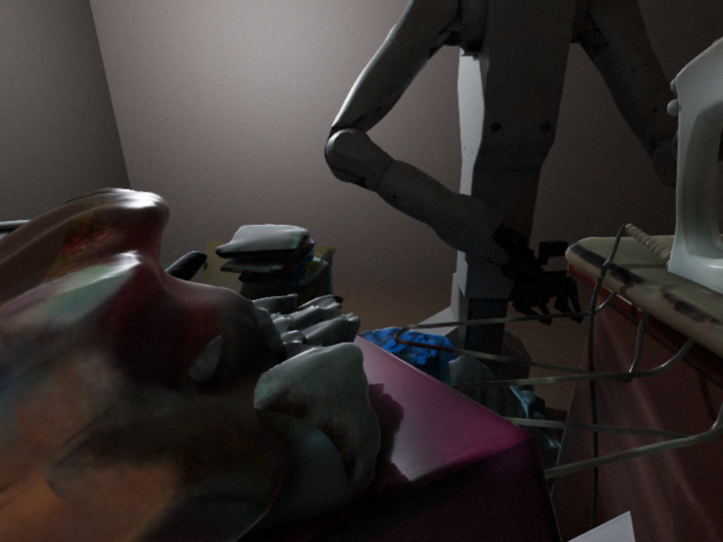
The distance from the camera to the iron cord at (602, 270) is 36.1 cm.
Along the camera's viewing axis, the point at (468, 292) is 125.4 cm out.
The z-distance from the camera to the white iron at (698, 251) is 33.9 cm.
